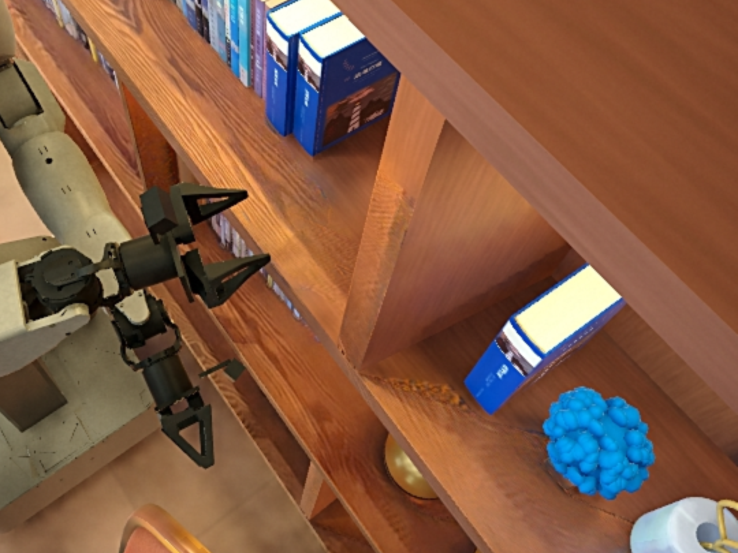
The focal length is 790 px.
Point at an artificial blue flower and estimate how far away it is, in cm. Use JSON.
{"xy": [597, 448], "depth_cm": 73.8}
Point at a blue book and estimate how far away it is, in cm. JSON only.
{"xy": [515, 355], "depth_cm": 80.5}
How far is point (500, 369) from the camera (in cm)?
85.0
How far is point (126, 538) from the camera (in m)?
1.266
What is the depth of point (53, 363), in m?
1.925
